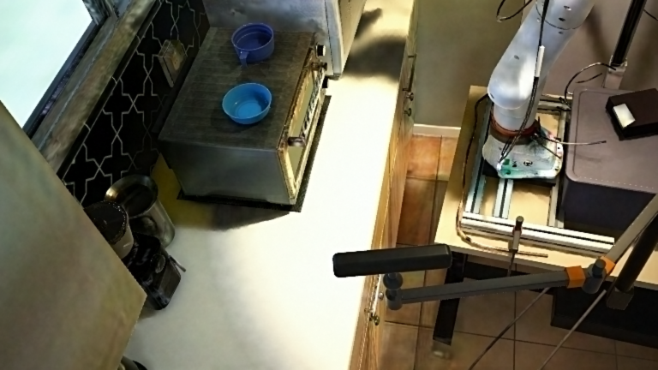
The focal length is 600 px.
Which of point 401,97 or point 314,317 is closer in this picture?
point 314,317

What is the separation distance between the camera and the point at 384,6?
80.60 inches

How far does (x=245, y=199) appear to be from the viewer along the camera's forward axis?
1.573 metres

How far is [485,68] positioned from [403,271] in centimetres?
183.7

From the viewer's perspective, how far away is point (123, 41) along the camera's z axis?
1.536m

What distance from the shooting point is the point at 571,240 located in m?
1.562

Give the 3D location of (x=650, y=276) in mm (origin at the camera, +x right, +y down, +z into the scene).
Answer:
(816, 231, 1520)

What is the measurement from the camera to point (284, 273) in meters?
1.466

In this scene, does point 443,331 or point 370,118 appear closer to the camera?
point 370,118

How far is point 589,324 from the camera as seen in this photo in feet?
6.740

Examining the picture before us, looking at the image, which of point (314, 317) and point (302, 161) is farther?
point (302, 161)

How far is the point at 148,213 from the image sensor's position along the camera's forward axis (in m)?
1.423

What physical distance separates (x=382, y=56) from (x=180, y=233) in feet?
2.761

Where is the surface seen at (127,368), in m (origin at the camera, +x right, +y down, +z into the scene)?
(-0.406, 0.370, 1.206)

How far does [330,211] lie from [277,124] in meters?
0.286

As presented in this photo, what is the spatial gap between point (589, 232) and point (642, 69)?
43.73 inches

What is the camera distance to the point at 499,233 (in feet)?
5.356
